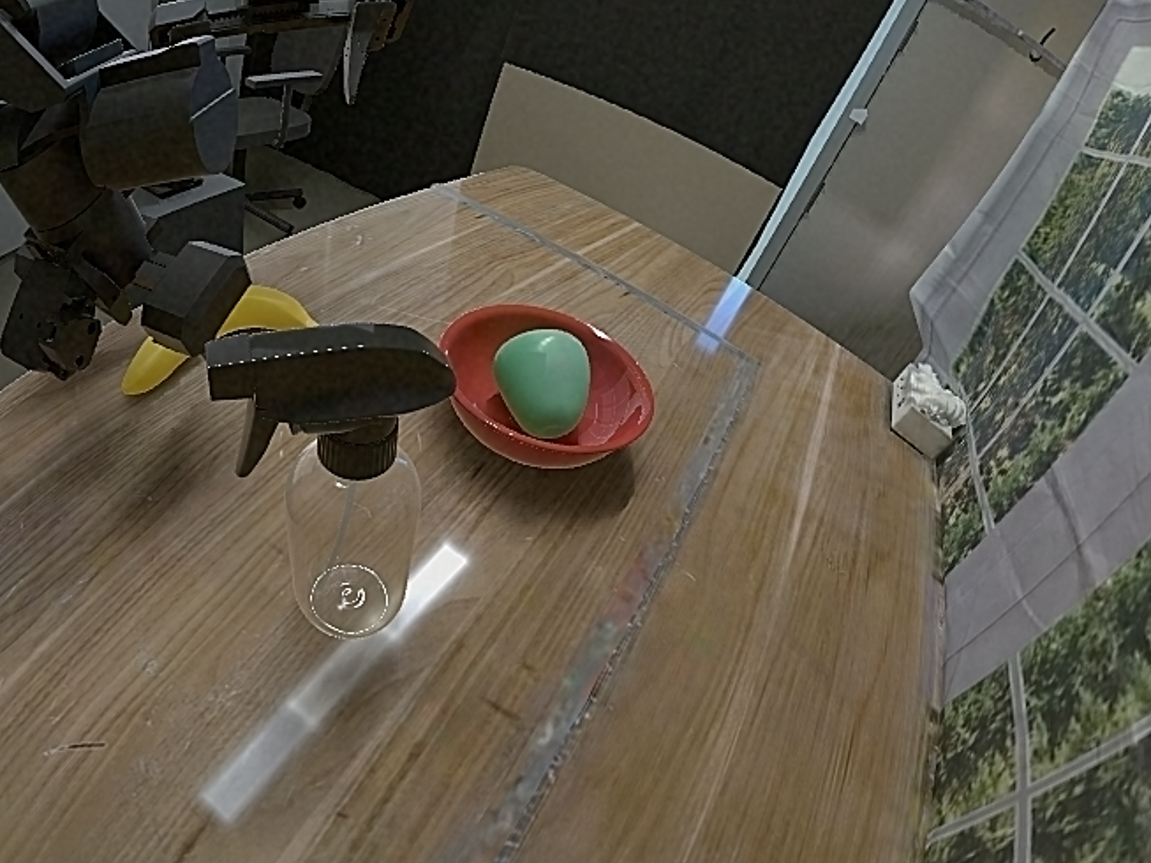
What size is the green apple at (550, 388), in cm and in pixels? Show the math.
True size: about 7.6 cm
Opposite edges: (523, 333), (571, 429)
Apparent size = sqrt((571 - 523)^2 + (429 - 333)^2) = 107 px
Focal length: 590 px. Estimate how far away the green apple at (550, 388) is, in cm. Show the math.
Distance from the camera = focal length * true size / apparent size = 590 * 7.6 / 107 = 41.9 cm
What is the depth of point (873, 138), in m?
1.462
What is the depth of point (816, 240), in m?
1.748
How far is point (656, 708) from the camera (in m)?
0.334
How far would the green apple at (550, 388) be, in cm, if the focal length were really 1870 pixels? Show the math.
Distance from the camera = focal length * true size / apparent size = 1870 * 7.6 / 107 = 132.8 cm
